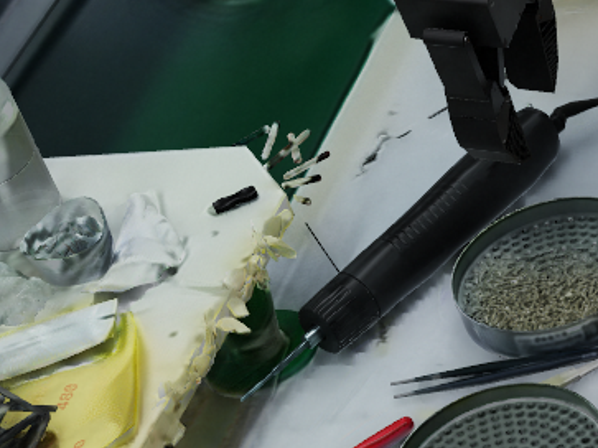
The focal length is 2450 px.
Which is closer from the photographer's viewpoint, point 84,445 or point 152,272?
point 84,445

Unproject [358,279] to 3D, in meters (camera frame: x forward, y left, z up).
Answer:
(1.376, -0.033, -0.031)

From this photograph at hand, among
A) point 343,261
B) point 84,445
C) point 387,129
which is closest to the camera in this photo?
point 84,445

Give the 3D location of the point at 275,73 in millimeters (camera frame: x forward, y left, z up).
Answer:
(1651, 16, 101)

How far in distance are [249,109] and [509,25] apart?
0.389 m

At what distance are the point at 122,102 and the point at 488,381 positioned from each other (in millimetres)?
457

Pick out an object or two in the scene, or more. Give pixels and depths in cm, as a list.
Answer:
- black power cord (565,112): 146.1 cm
- black electric screwdriver (394,249): 138.8 cm

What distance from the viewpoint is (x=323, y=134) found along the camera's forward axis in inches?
61.95

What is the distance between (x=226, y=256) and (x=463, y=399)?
15.6cm

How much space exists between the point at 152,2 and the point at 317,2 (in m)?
0.141

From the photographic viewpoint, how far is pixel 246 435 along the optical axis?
135.6cm

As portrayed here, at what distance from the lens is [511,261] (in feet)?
4.544

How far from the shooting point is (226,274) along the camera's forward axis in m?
1.313

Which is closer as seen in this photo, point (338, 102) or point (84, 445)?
point (84, 445)

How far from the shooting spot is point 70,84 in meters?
1.727

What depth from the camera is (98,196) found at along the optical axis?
143.1 centimetres

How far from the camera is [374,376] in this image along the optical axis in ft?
4.464

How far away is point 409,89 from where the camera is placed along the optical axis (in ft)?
5.183
